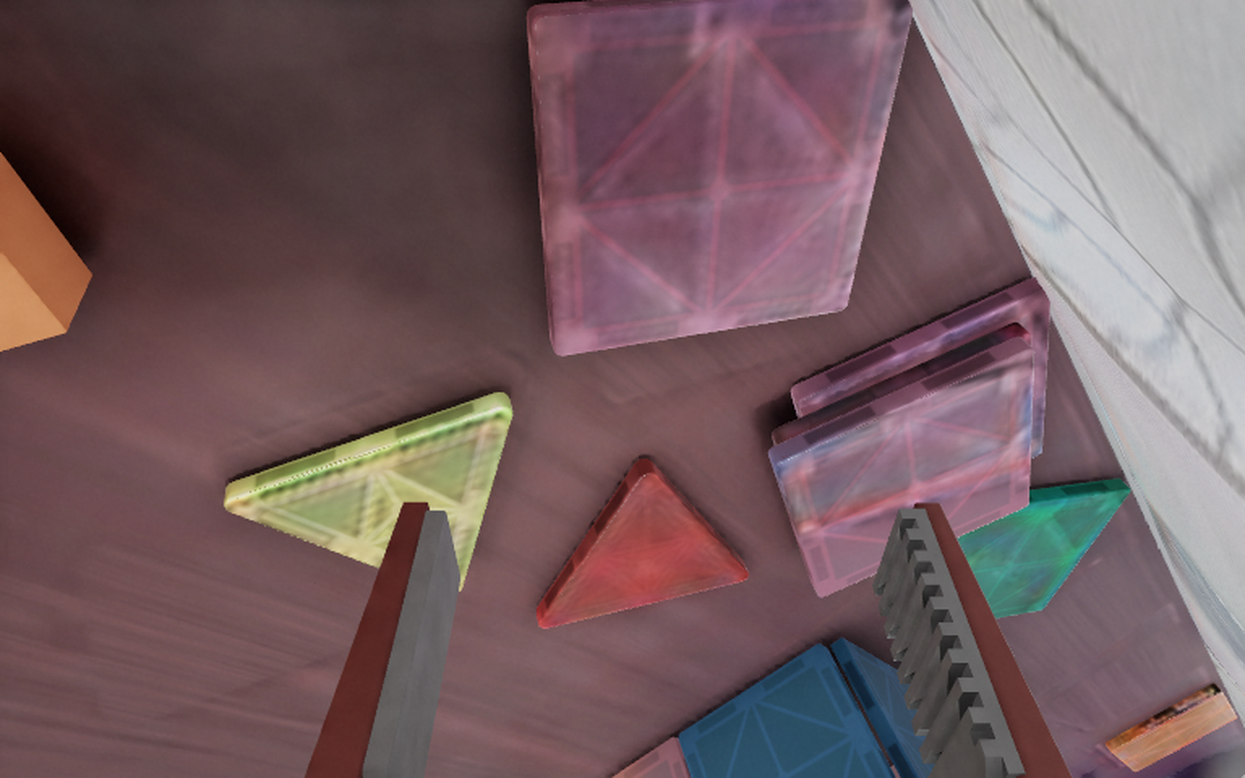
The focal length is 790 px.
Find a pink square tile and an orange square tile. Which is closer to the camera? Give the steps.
Pink square tile: at (650, 208), depth ≈ 16.4 cm
Orange square tile: at (1150, 738), depth ≈ 50.0 cm
Compare the depths: 16.4 < 50.0
Answer: pink square tile
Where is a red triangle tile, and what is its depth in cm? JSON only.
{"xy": [636, 537], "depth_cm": 23.3}
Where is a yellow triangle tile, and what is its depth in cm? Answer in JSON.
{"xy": [368, 480], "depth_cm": 19.1}
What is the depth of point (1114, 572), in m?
0.35
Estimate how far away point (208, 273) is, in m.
0.15
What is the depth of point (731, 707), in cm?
32.5
